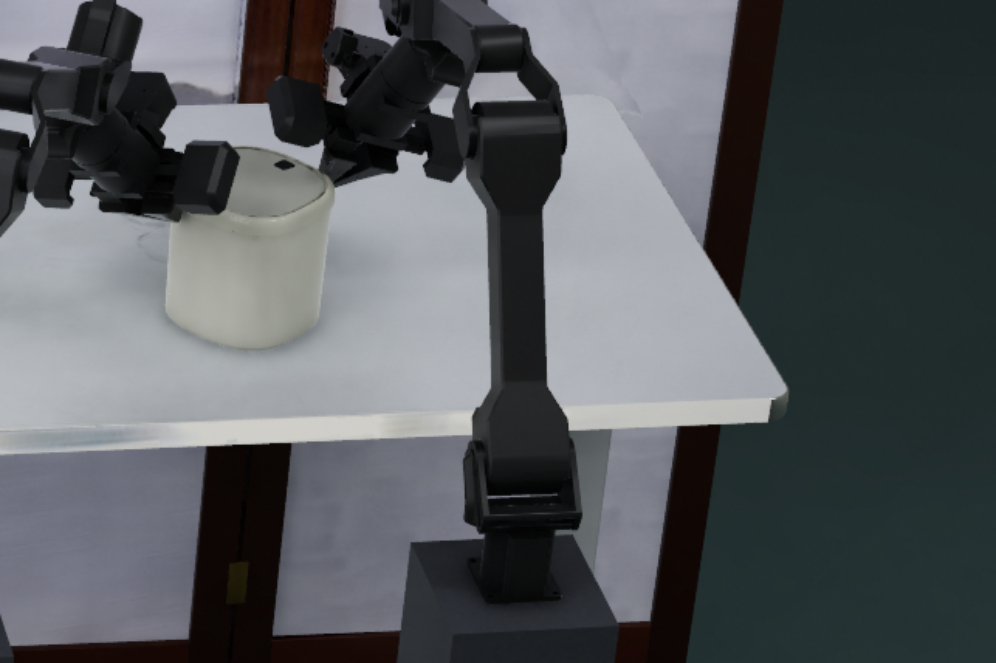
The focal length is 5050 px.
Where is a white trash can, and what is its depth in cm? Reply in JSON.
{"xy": [281, 287], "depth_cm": 441.5}
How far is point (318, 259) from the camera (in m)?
4.44
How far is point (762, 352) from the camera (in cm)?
450.8
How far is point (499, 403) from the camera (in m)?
4.08
